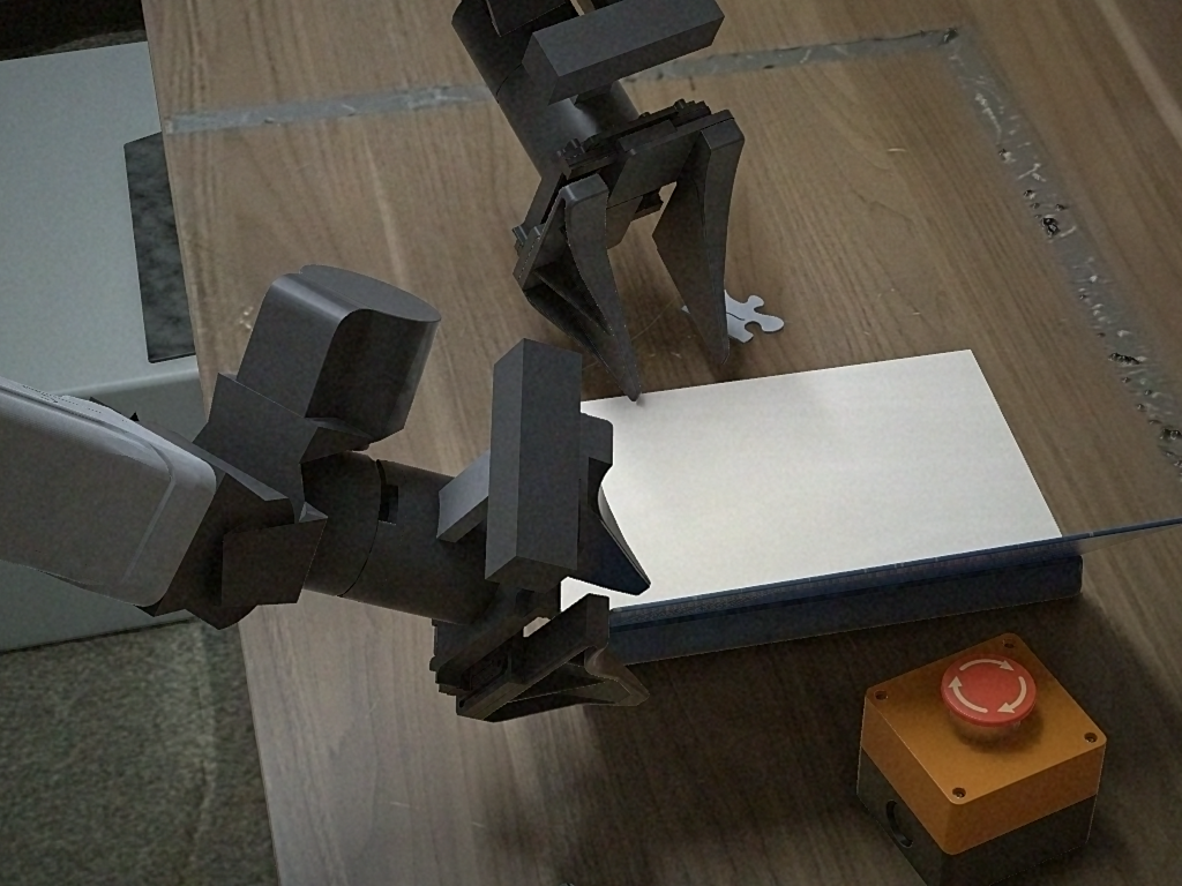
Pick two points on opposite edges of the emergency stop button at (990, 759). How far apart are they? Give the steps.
Actual span ~ 10.4 cm
Edge pixels: (870, 811), (1089, 717)
Span in pixels = sqrt((1089 - 870)**2 + (811 - 717)**2) = 238 px
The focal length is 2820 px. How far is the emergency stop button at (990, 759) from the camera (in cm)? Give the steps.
Distance from the camera = focal length * actual span / span in pixels = 2820 * 10.4 / 238 = 123.2 cm
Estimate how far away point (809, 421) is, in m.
1.36
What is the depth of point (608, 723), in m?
1.25
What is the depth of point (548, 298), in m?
1.39
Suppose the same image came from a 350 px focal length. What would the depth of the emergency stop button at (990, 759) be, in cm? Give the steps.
Distance from the camera = focal length * actual span / span in pixels = 350 * 10.4 / 238 = 15.3 cm
